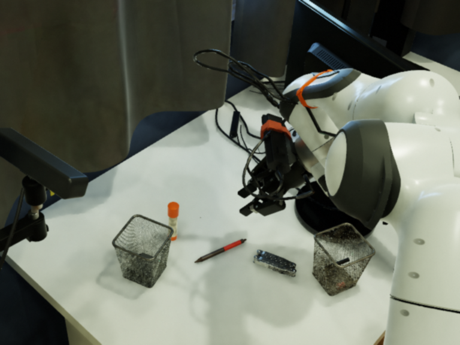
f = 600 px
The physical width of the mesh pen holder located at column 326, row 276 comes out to 14 centimetres.
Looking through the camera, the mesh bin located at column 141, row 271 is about 124 centimetres away.
